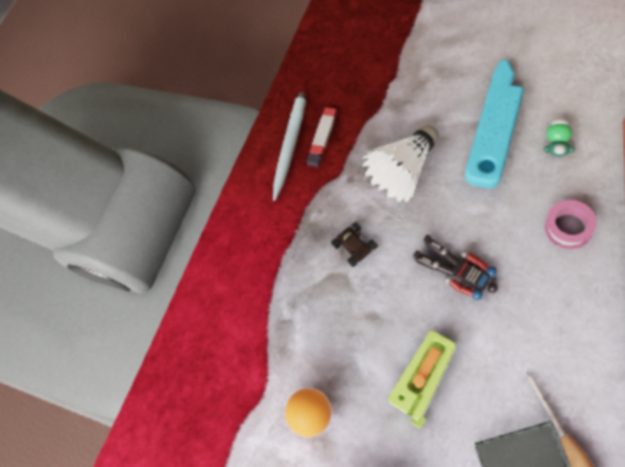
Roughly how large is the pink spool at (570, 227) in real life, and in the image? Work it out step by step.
Actual size ≈ 4.5 cm
Edges: (570, 200), (570, 249)
Size in pixels = 249 − 200 = 49 px
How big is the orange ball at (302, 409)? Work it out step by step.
Actual size ≈ 3.8 cm
Edges: (287, 402), (328, 422)
Size in pixels = √((328 − 287)² + (422 − 402)²) = 46 px
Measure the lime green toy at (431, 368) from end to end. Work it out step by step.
Actual size ≈ 7.2 cm
Edges: (404, 413), (449, 340)
Size in pixels = √((449 − 404)² + (413 − 340)²) = 86 px
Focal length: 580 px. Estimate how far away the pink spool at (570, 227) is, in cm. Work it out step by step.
Depth = focal length × actual size / size in pixels = 580 × 4.5 / 49 = 53.3 cm
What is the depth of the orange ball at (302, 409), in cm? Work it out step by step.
Depth = focal length × actual size / size in pixels = 580 × 3.8 / 46 = 47.9 cm
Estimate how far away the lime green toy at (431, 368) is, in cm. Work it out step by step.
Depth = focal length × actual size / size in pixels = 580 × 7.2 / 86 = 48.6 cm
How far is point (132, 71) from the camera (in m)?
1.476
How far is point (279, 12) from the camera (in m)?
1.460
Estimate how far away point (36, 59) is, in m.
1.571
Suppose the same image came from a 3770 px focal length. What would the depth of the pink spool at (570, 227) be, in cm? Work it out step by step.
Depth = focal length × actual size / size in pixels = 3770 × 4.5 / 49 = 346.2 cm
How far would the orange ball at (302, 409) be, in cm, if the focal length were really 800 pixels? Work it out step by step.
Depth = focal length × actual size / size in pixels = 800 × 3.8 / 46 = 66.1 cm
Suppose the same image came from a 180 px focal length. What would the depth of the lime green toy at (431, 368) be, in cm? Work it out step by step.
Depth = focal length × actual size / size in pixels = 180 × 7.2 / 86 = 15.1 cm
